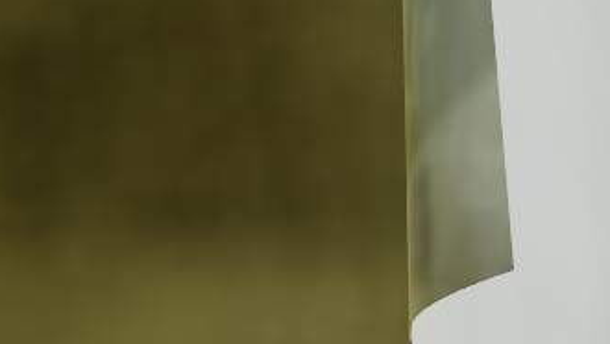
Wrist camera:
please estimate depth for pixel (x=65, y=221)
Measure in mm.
I'd estimate 179 mm.
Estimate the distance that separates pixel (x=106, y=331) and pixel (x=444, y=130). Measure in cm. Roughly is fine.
approx 13 cm
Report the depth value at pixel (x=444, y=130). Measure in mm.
Depth: 64 mm.
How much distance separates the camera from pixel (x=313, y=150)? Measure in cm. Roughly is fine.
18 cm or so.
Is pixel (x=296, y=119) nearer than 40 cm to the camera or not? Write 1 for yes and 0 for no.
1
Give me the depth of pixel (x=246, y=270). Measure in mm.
That's 172 mm.
